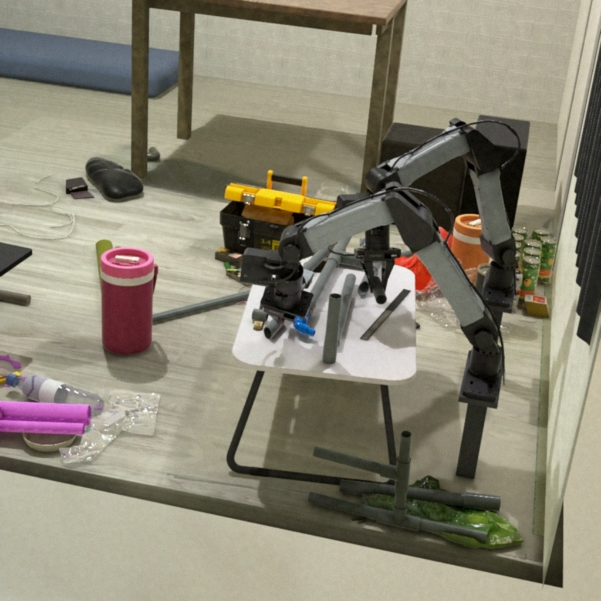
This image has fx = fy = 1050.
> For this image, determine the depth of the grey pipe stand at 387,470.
206 centimetres
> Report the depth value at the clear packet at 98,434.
234 centimetres
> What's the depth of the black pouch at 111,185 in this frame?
364 centimetres
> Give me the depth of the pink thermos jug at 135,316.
264 centimetres
